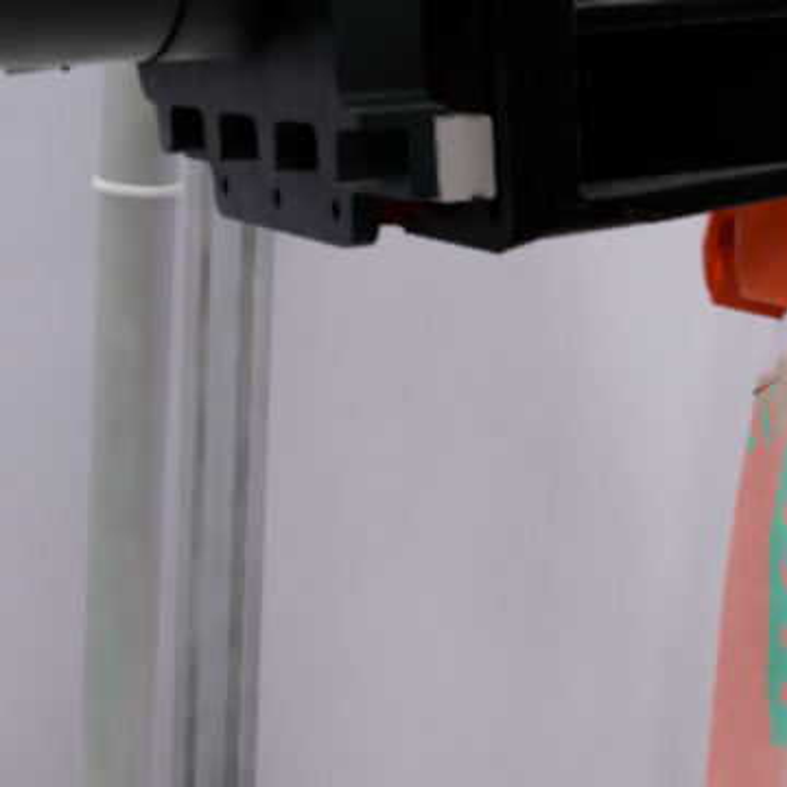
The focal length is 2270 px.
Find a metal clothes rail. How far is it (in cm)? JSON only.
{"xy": [138, 444], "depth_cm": 66.9}
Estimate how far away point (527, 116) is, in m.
0.250
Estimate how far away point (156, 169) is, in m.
0.651
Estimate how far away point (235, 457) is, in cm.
108.9
